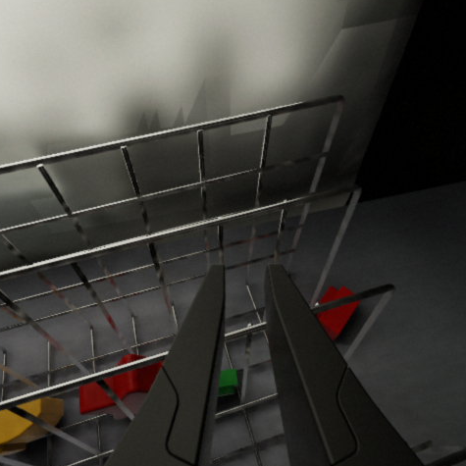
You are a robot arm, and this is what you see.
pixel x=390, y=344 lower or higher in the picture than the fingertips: lower
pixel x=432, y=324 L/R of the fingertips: right
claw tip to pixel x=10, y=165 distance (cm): 8.7
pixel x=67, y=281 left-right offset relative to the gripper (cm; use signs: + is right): -12.5
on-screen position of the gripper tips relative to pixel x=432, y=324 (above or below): above
